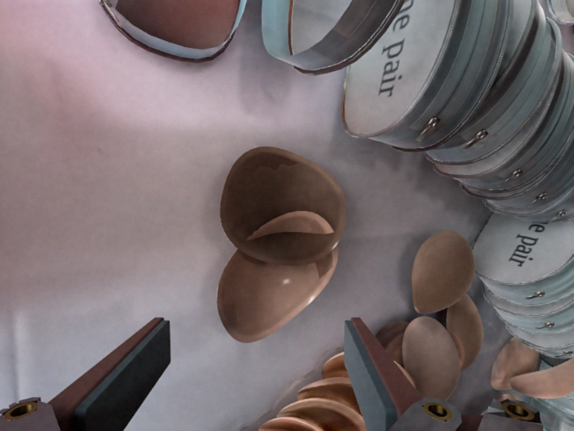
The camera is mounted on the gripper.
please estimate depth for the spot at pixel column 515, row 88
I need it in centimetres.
Maybe 26.1cm.

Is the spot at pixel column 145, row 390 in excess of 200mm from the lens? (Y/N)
N

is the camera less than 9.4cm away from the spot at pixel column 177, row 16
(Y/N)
N

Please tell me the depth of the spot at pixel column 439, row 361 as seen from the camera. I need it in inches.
Depth: 15.2in.

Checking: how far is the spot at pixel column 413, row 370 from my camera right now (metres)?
It's roughly 0.385m from the lens.

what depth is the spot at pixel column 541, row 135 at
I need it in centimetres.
Approximately 29.3cm.

